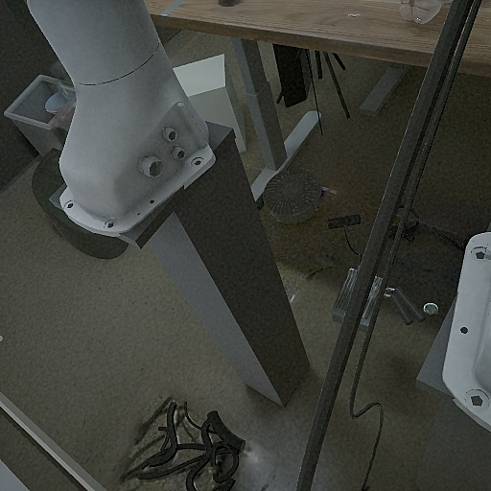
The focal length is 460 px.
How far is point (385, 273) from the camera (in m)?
0.28
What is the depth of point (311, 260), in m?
1.52
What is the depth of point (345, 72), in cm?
206.5
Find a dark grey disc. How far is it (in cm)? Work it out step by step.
Location: (282, 204)
Opposite edges: (272, 215), (313, 174)
Size in the image = sqrt((313 - 272)**2 + (215 - 174)**2) = 58 px
Physical size ~ 21.3 cm
Depth = focal length * physical size / size in the image = 460 * 21.3 / 58 = 168.9 cm
